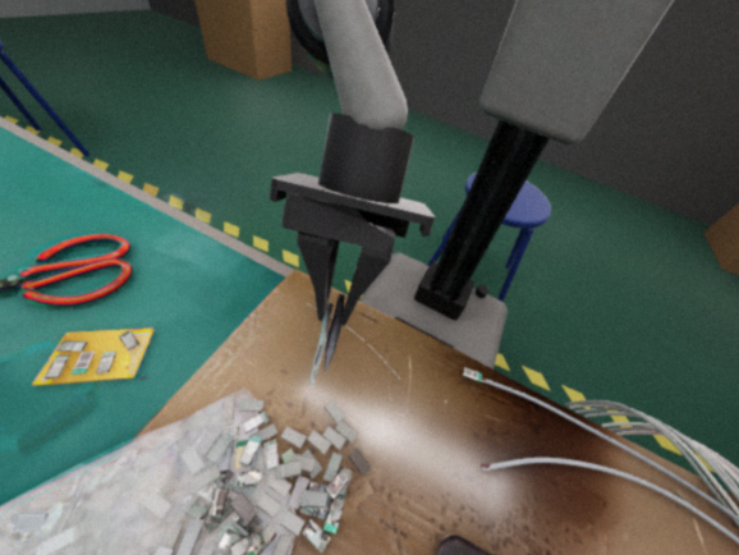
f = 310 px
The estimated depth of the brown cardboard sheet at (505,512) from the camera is 9.0 inches.
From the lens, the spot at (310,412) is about 10.1 inches away.
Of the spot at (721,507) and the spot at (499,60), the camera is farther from the spot at (499,60).
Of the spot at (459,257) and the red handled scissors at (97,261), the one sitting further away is the spot at (459,257).
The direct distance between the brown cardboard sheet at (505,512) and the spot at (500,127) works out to 23.6 inches.
